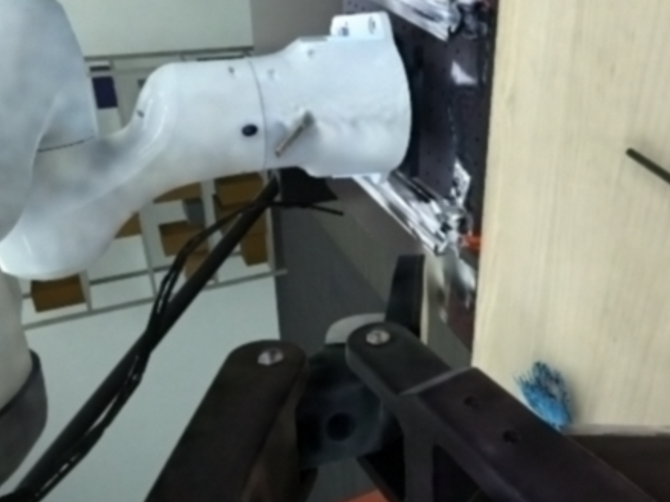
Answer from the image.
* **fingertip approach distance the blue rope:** 14.3 cm
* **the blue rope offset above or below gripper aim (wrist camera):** down 14.4 cm
